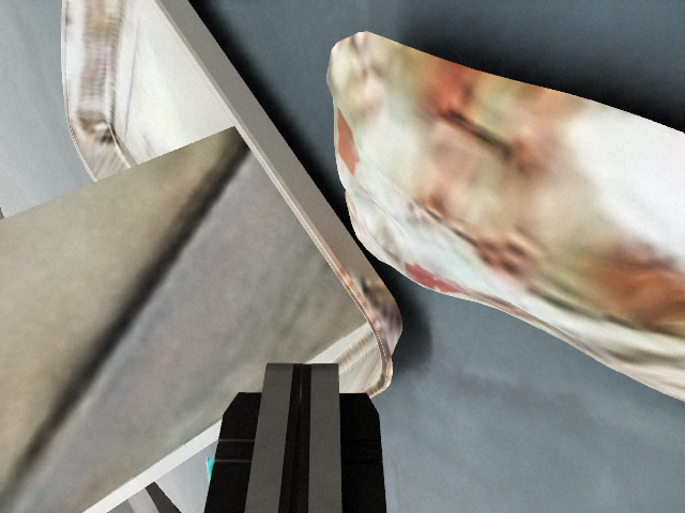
farther from camera (the snack bag near [604, 204] vs the spot at [104, 445]): spot at [104, 445]
closest to lens, the spot at [381, 412] or the spot at [20, 97]: spot at [381, 412]
the spot at [194, 366]/the spot at [408, 160] closer to camera: spot at [408, 160]
point-to-point distance the spot at [20, 97]–the snack bag near [604, 204] (centimeters): 53.8
relative depth the spot at [508, 479] wrt the spot at [405, 258] (centimeters): 6.3
the spot at [194, 366] / the spot at [104, 445] distance (centimeters): 4.1
measured distance the spot at [381, 412] to the spot at [508, 479] (centimeters): 7.8
